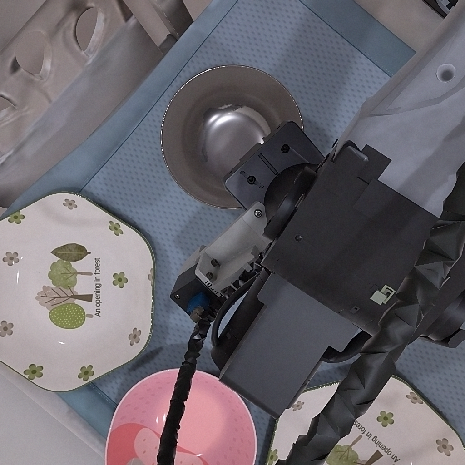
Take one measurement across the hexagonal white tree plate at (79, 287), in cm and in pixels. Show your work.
True span ~ 19.3 cm
Edges: (77, 193), (77, 389)
Span in pixels = 389 - 193 = 196 px
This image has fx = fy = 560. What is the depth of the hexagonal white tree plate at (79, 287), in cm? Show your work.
Depth = focal length * true span / span in pixels = 560 * 19.3 / 196 = 55.1 cm
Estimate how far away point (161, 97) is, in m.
0.570
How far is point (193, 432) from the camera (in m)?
0.564
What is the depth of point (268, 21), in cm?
56.2
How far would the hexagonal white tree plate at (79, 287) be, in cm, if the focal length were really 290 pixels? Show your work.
Depth = focal length * true span / span in pixels = 290 * 19.3 / 196 = 28.6 cm
